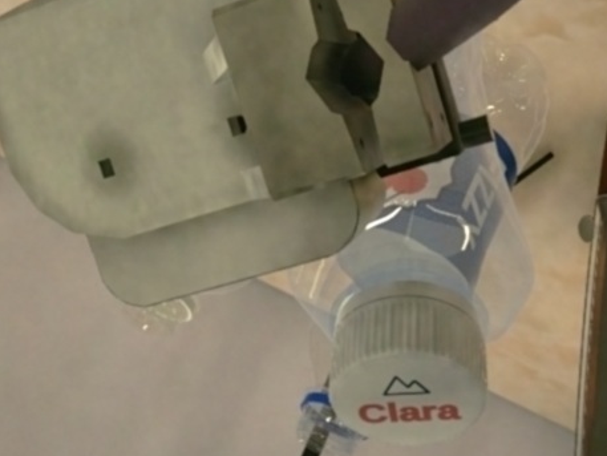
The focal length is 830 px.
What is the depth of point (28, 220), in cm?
75.0
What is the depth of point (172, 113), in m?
0.111
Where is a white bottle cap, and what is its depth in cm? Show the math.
Pixel: (393, 372)
Opposite edges: (330, 370), (487, 370)
Size in the image = 487 - 330 = 157 px
Physical size: about 2.9 cm
Distance from the camera = focal length * physical size / size in the image = 830 * 2.9 / 157 = 15.3 cm
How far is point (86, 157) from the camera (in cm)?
11.5
